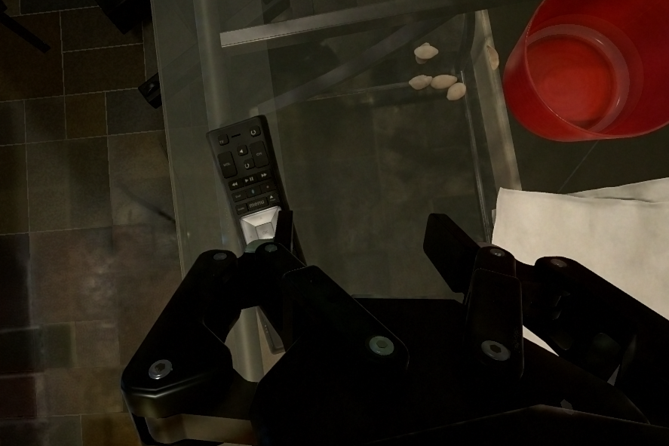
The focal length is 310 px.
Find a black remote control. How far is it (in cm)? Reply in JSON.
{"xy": [245, 158], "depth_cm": 24.8}
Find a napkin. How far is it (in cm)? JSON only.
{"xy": [661, 195], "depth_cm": 25.2}
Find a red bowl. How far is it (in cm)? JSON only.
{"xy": [626, 78], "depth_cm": 25.4}
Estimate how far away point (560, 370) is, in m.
0.073
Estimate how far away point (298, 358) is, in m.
0.075
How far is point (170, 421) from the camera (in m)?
0.069
